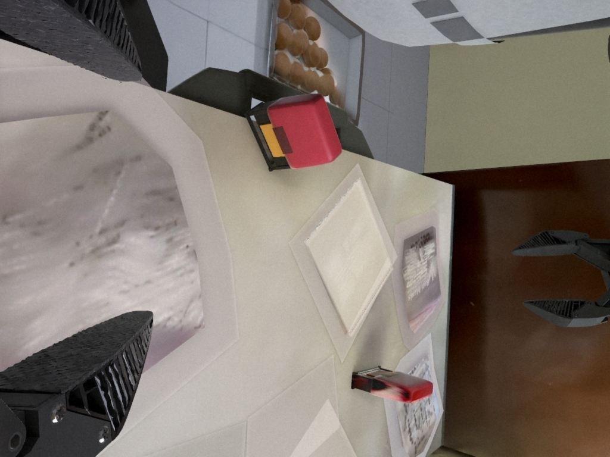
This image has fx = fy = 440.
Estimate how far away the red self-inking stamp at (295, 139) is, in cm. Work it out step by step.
Actual span ≈ 7.4 cm
Endpoints: (281, 98), (305, 167)
Span in the image = √((305 - 281)² + (167 - 98)²) = 73 px
Depth = focal length × actual span / span in the image = 440 × 7.4 / 73 = 44.6 cm
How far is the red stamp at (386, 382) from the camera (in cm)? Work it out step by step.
Actual span ≈ 11.1 cm
Endpoints: (352, 373), (429, 395)
Span in the image = √((429 - 352)² + (395 - 373)²) = 80 px
Depth = focal length × actual span / span in the image = 440 × 11.1 / 80 = 61.0 cm
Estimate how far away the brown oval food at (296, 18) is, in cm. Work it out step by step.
Actual span ≈ 9.0 cm
Endpoints: (296, 4), (296, 28)
Span in the image = 28 - 4 = 24 px
Depth = focal length × actual span / span in the image = 440 × 9.0 / 24 = 165.0 cm
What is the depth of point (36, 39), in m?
0.135
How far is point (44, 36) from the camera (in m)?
0.134
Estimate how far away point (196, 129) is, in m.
0.422
